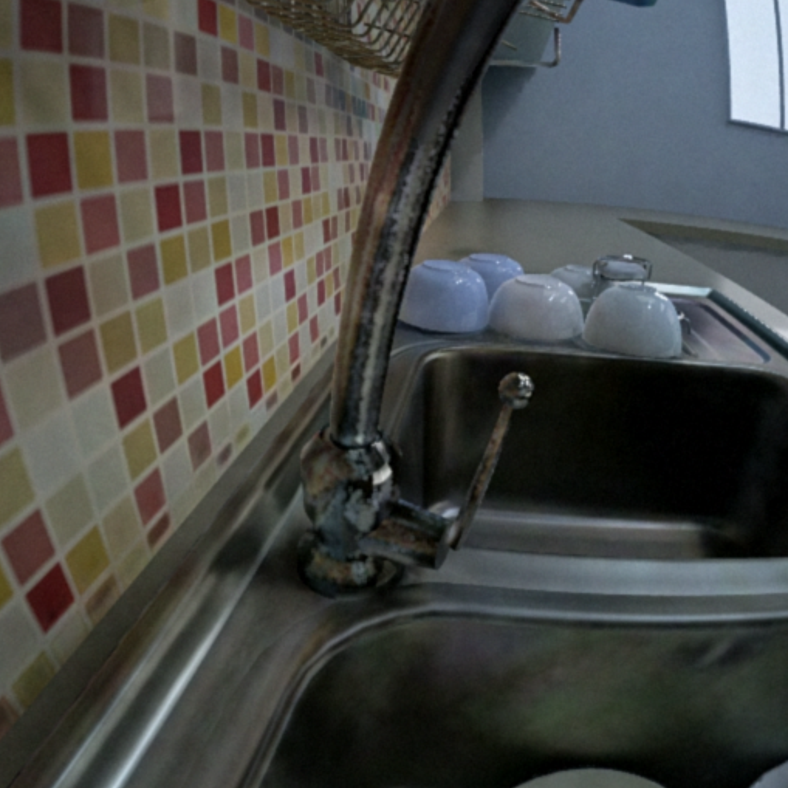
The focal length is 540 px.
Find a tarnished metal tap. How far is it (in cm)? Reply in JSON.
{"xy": [344, 491], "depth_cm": 20.4}
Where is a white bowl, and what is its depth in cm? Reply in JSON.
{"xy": [621, 307], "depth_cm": 46.0}
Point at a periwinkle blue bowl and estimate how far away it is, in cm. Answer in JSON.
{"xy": [451, 291], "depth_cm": 54.5}
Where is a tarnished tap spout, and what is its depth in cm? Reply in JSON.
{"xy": [420, 143], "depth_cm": 12.2}
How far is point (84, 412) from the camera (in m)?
0.193
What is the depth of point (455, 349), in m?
0.494
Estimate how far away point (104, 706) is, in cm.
15.5
